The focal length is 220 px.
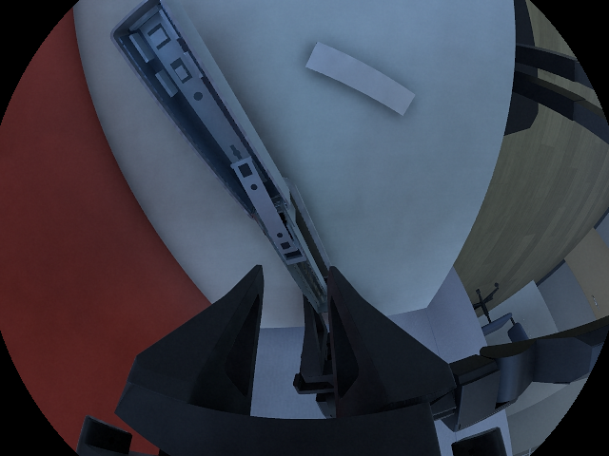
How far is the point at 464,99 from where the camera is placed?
8.5 cm

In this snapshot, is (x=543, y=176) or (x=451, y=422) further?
(x=543, y=176)

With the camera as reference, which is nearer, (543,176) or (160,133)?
(160,133)

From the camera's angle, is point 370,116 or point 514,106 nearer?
point 370,116

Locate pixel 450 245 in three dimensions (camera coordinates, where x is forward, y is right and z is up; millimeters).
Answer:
(166, 129, -16)

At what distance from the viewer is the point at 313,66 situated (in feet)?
0.249

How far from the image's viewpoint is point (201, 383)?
0.122 ft

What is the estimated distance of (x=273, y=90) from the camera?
0.088m

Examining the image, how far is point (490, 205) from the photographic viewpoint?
43.52 inches

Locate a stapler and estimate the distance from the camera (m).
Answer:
(173, 78), 0.056 m

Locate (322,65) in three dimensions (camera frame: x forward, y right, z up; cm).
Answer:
(7.5, 0.7, 6.9)

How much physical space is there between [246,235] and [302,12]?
0.136 meters

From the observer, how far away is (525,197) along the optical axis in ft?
3.429

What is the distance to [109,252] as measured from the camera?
0.096m

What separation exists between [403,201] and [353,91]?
7.7 cm

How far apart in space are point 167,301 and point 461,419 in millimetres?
397

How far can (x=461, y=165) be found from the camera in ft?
0.373

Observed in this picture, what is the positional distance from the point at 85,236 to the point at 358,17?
172 mm
